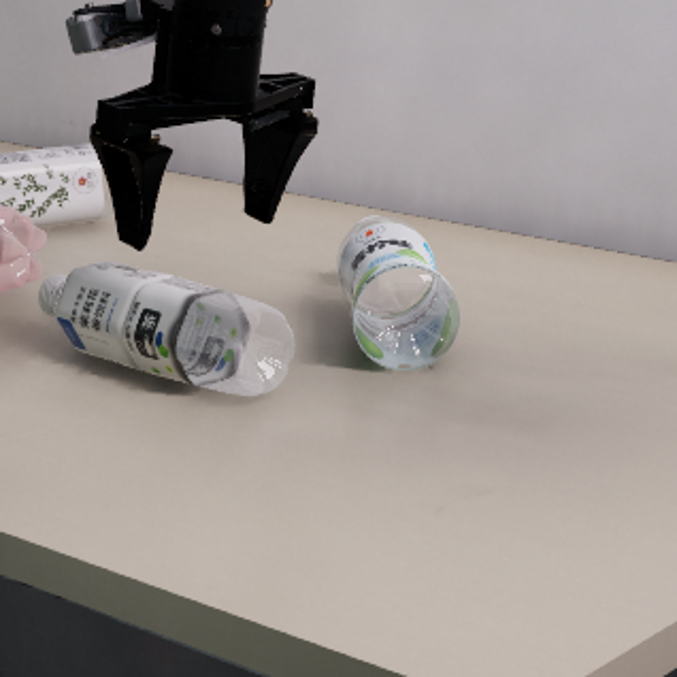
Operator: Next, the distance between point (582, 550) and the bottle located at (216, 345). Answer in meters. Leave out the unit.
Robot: 0.30
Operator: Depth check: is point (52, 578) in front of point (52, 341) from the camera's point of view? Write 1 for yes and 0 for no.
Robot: 1
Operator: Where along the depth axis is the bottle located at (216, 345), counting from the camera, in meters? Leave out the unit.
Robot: 1.26
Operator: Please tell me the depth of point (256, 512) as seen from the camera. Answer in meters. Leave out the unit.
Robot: 1.10
